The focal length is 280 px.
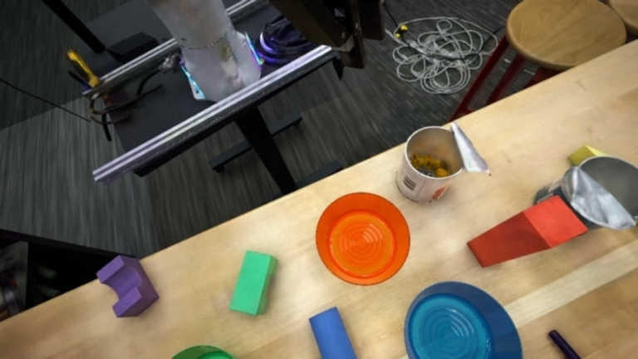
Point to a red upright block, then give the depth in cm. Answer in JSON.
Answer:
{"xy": [545, 216], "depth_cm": 24.9}

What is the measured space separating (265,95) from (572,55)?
3.106 ft

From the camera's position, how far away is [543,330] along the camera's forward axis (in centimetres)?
33.9

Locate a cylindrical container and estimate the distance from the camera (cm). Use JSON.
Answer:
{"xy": [424, 181], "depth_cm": 35.6}

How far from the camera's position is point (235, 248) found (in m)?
0.425

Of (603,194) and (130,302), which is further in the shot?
(130,302)

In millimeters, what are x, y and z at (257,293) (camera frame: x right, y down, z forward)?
(-79, 145, 360)

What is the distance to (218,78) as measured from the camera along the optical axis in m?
0.586

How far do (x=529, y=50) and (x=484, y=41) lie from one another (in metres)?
1.078

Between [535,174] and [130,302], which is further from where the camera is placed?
[535,174]

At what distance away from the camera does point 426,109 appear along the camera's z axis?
1.653m

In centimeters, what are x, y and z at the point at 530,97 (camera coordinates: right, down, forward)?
(35.1, -13.6, 47.0)

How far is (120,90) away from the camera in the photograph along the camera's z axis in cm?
69.1

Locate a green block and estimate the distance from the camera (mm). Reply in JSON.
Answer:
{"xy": [250, 272], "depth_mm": 372}

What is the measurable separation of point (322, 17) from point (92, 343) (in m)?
0.506

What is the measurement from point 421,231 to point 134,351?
42.6 centimetres

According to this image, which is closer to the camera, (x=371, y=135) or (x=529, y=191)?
(x=529, y=191)

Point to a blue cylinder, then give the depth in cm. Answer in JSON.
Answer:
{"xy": [329, 327], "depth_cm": 33.3}

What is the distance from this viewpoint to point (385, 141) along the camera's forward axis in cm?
160.4

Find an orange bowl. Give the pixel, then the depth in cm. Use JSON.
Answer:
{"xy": [360, 243], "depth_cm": 40.1}

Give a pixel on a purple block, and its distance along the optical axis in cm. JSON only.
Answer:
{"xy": [130, 294], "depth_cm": 37.6}

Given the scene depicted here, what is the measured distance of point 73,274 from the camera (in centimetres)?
136.4

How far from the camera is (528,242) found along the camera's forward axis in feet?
0.863
